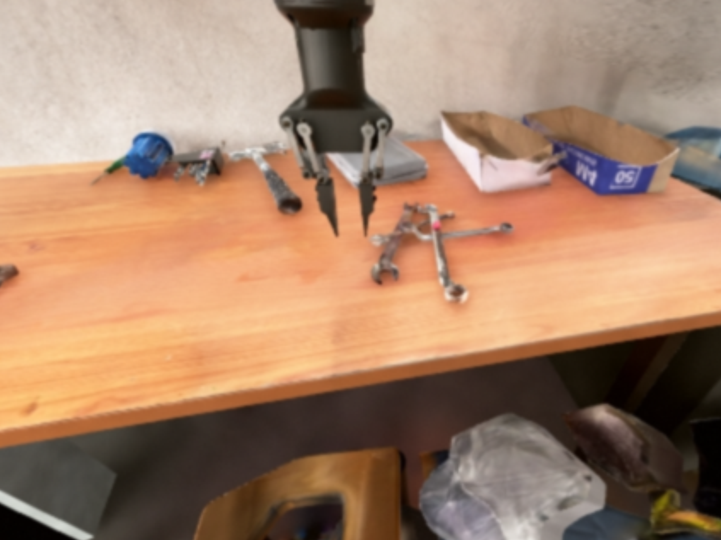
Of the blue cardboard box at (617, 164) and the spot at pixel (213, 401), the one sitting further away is the blue cardboard box at (617, 164).
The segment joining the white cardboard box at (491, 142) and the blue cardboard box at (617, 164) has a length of 31 cm.
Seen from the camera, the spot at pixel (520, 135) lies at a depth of 56 cm.
